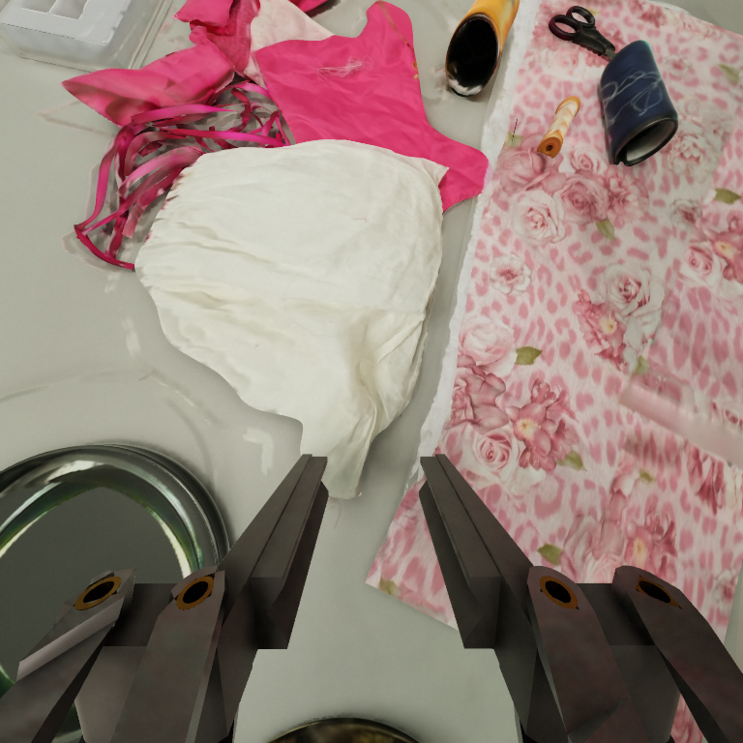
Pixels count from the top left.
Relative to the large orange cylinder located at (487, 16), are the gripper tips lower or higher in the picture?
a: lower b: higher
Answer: a
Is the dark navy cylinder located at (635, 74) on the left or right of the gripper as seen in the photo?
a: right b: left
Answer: a
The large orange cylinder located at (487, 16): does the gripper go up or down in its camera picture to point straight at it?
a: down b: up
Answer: b
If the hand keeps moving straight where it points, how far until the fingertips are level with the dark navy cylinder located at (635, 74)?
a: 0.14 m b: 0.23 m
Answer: a
